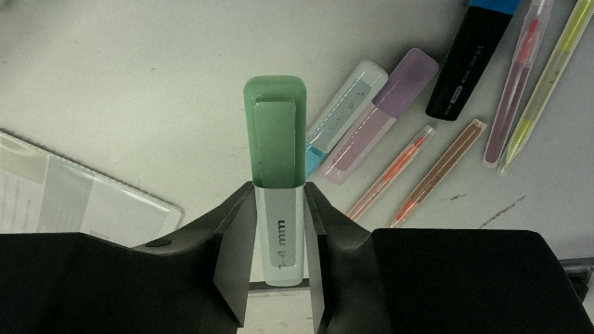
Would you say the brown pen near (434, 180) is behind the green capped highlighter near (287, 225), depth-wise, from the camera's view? Yep
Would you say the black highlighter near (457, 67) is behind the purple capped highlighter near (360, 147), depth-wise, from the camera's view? Nope
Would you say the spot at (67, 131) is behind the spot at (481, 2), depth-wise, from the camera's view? Yep
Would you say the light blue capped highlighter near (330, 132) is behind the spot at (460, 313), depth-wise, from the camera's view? Yep
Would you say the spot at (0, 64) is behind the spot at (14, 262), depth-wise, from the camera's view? Yep
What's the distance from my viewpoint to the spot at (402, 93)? 21.7 centimetres
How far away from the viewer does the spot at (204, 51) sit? 22.4 centimetres
